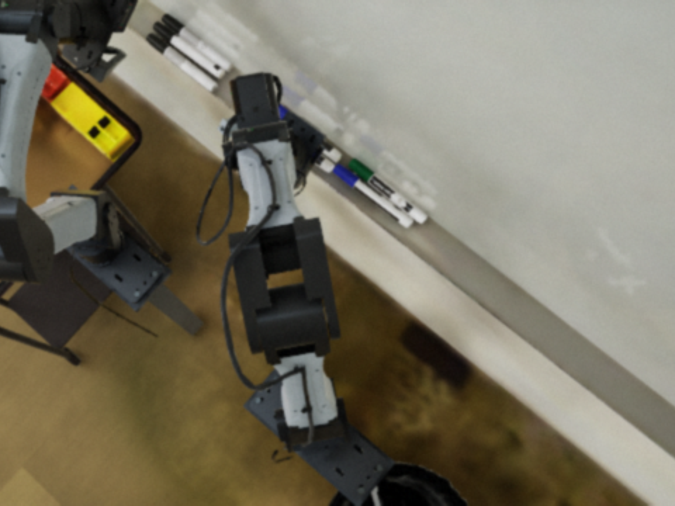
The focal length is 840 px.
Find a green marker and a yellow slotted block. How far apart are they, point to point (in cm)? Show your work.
Green marker: at (386, 190), depth: about 122.5 cm
Yellow slotted block: at (118, 138), depth: about 133.7 cm
Gap across the image: about 42.0 cm
Depth gap = 133.7 - 122.5 = 11.2 cm
Straight-line distance = sqrt(gap across the image^2 + depth gap^2) = sqrt(42.0^2 + 11.2^2) = 43.5 cm
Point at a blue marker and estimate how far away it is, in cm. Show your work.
Pixel: (366, 189)
Edges: (355, 182), (410, 224)
Size in the image = sqrt((410 - 355)^2 + (224 - 182)^2) = 69 px
True size: about 10.0 cm
Depth = focal length * true size / size in the image = 840 * 10.0 / 69 = 121.7 cm
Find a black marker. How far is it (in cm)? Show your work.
Pixel: (217, 58)
Edges: (181, 30), (231, 68)
Size in the image = sqrt((231 - 181)^2 + (68 - 30)^2) = 63 px
True size: about 10.2 cm
Depth = focal length * true size / size in the image = 840 * 10.2 / 63 = 136.0 cm
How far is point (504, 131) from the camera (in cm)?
83.3
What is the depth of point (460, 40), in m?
0.748
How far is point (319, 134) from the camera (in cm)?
113.3
